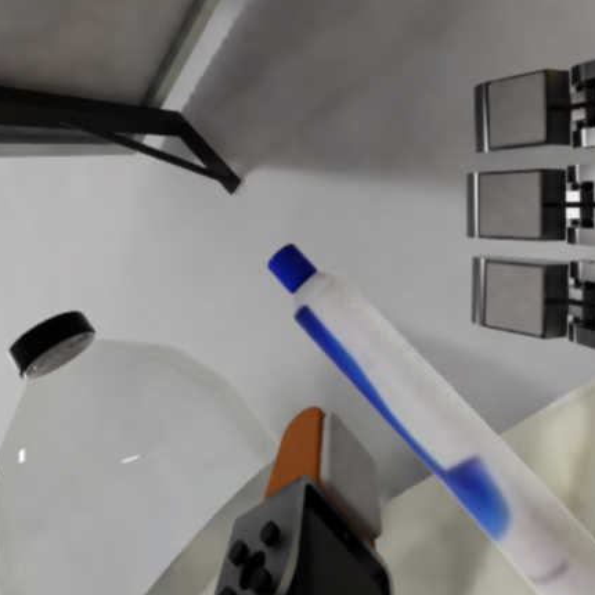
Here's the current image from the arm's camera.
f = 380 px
From where this photo was taken, how far away is point column 195, row 7? Use cm.
Answer: 28.7 cm, roughly.
Who's farther from the camera here, point column 69, row 321 or point column 534, row 576?
Answer: Point column 69, row 321 is further.
How far is point column 534, row 576 to point column 195, row 7? Use cm.
Answer: Roughly 42.2 cm in a straight line.
I'm wondering how far point column 69, row 321 is from point column 145, row 57. Use cm.
Answer: I'd say 23.1 cm.
Give me the depth of point column 145, row 57. Use cm.
Answer: Estimated at 30.8 cm.
Which is nearer in depth, point column 544, row 296 or point column 136, row 29?
Answer: Should be point column 544, row 296.
Give me the range from the camera to point column 468, row 187. Use cm.
Answer: Depth: 15.5 cm.
